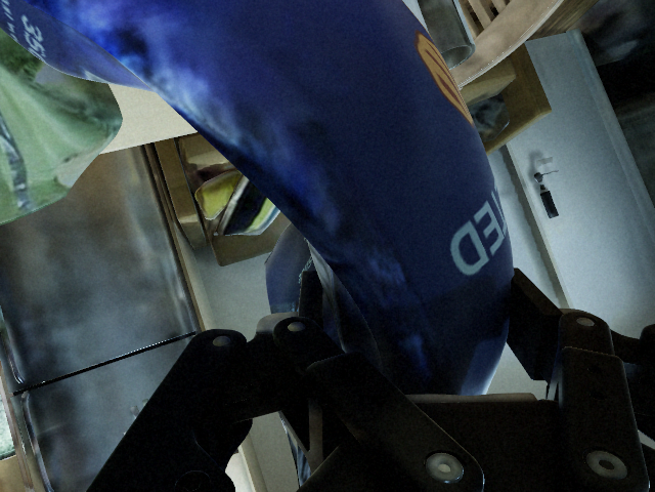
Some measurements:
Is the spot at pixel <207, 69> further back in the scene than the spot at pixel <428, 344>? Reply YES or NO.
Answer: NO.
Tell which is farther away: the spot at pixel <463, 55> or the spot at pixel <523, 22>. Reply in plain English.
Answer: The spot at pixel <523, 22> is further away.
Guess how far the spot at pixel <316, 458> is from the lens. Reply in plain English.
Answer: Depth: 108 millimeters.
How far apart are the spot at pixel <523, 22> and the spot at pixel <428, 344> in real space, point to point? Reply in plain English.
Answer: It's about 887 millimeters.
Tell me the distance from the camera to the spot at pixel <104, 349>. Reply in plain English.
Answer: About 1893 millimeters from the camera.
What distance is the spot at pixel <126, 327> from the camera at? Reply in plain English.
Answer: About 1921 millimeters.
